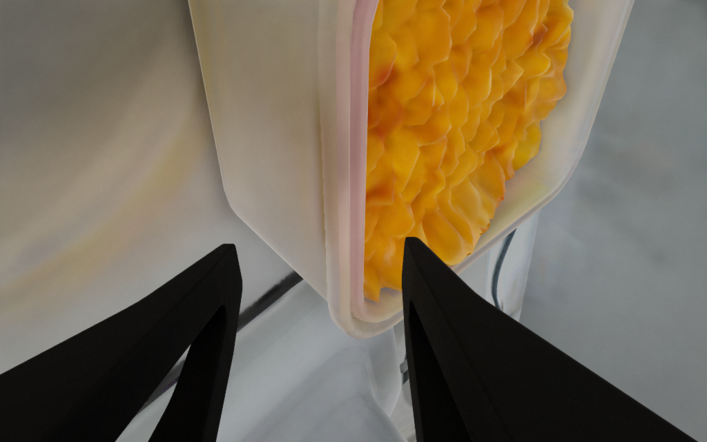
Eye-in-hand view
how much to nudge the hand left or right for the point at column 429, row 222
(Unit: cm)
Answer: 4.5 cm right
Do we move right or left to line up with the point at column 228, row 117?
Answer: Left
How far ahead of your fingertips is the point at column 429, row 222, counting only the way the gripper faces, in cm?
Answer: 9.3 cm
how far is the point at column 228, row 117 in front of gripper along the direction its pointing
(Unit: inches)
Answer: 3.7 in
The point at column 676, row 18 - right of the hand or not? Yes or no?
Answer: Yes
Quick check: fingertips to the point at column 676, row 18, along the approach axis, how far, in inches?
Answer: 12.9 in
